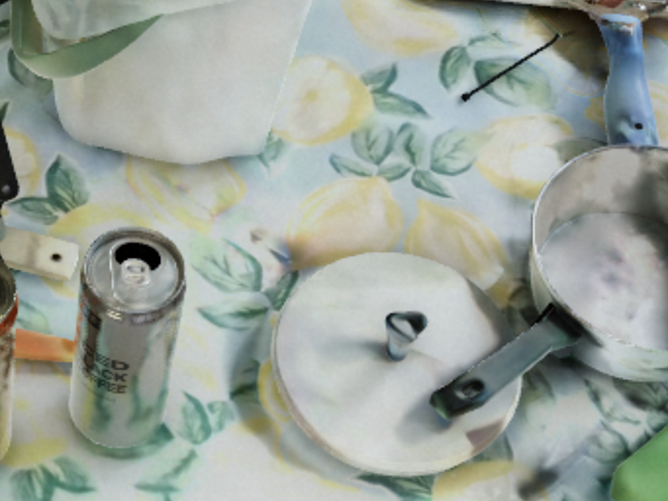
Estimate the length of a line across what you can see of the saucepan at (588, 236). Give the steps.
Physical size ~ 14.4 cm
Endpoints: (574, 156), (613, 375)
Apparent size = sqrt((613 - 574)**2 + (375 - 156)**2) = 222 px
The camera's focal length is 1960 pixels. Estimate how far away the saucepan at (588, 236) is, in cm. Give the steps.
Distance from the camera = focal length * physical size / apparent size = 1960 * 14.4 / 222 = 127.1 cm
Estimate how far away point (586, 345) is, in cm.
119.9
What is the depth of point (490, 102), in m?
1.332
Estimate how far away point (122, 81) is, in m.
1.183
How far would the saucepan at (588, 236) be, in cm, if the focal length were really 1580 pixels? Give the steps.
Distance from the camera = focal length * physical size / apparent size = 1580 * 14.4 / 222 = 102.5 cm
